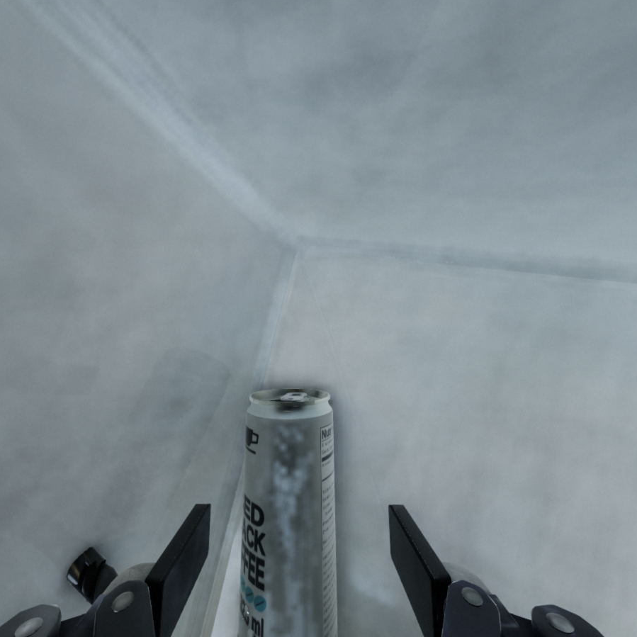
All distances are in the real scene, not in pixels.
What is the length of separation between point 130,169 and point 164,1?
47 millimetres

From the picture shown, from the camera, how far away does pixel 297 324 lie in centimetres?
20.0

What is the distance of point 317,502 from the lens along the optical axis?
134 mm

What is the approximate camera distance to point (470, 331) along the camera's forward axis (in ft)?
0.55

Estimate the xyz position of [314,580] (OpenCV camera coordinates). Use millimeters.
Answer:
(-3, 136, 128)

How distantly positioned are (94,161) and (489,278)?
21.1 cm

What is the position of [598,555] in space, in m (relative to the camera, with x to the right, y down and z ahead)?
(0.147, 0.125, 0.140)

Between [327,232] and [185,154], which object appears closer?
[185,154]

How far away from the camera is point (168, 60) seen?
2.79 inches

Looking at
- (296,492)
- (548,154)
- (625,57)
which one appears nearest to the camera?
(625,57)

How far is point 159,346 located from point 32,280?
5.0 centimetres

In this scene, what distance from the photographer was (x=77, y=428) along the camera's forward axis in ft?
0.27

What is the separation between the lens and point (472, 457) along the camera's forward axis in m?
0.16

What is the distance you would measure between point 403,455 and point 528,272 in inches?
5.69

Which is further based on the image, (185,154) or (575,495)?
(575,495)

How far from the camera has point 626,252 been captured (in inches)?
5.16

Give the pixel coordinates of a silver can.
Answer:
[273,603]

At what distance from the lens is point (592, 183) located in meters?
0.09
